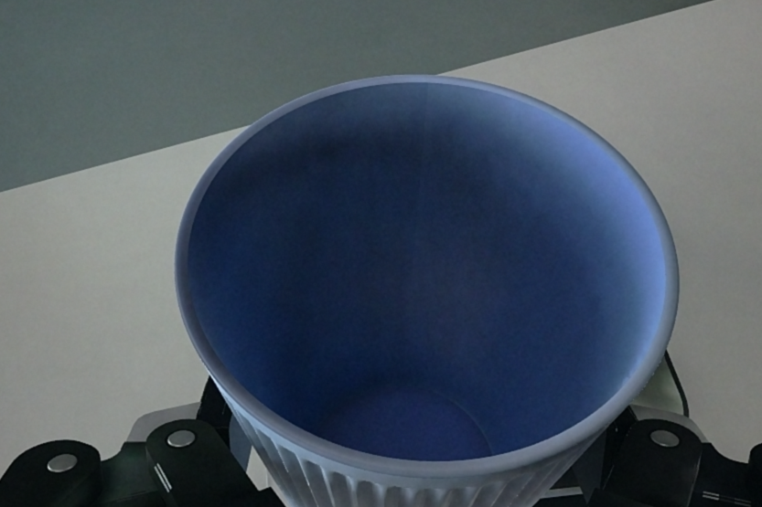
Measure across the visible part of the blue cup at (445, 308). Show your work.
Physical span: about 8.3 cm
Edges: (310, 93), (555, 483)
Apparent span = sqrt((555 - 310)^2 + (483 - 93)^2) = 461 px
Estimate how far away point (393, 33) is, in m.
1.654
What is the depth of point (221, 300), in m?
0.147
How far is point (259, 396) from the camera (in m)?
0.169
